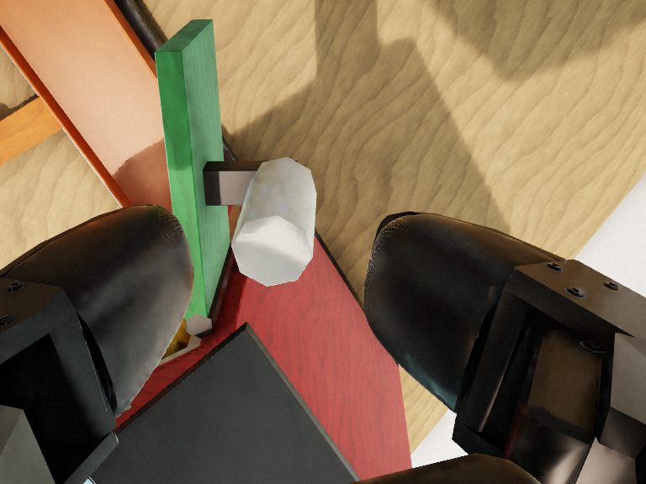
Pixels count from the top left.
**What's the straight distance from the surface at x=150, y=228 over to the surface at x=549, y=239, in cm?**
They're about 18.7 centimetres apart.

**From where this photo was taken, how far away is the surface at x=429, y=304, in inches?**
Estimated at 3.8 inches.

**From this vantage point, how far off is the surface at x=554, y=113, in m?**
0.241 metres from the camera.

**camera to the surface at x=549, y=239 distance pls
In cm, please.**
Maybe 26.0 centimetres.

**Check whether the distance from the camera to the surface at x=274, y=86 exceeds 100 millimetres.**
Yes.

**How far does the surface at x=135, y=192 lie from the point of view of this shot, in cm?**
Depth: 24.5 centimetres.

